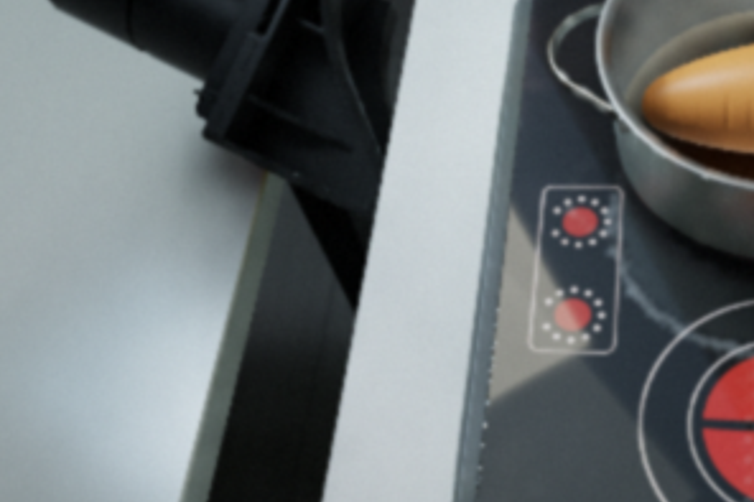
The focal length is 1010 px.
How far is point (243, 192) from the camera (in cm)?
54.7
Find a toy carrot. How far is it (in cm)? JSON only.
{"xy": [734, 103], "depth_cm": 33.0}
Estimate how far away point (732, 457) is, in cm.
30.7
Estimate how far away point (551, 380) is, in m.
0.327
